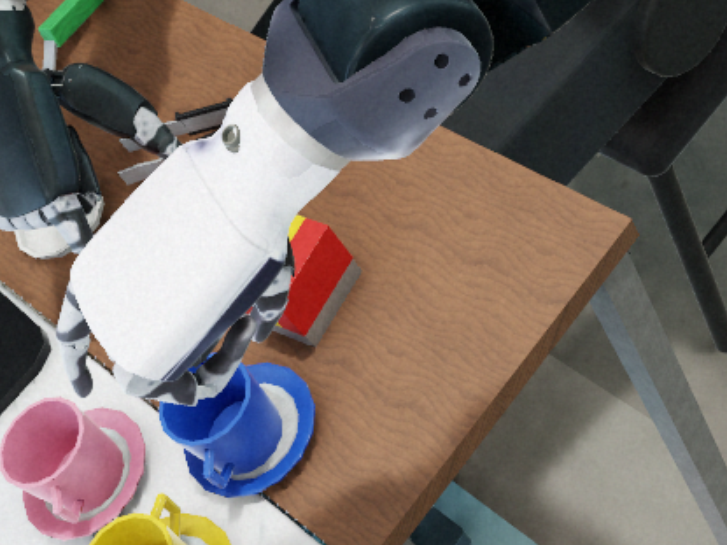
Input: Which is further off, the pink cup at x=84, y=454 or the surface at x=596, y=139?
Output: the surface at x=596, y=139
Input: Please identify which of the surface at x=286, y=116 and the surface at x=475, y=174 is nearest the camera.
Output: the surface at x=286, y=116
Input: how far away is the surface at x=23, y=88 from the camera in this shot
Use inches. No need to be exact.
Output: 33in
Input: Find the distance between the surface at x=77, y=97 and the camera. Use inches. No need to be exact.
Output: 34in
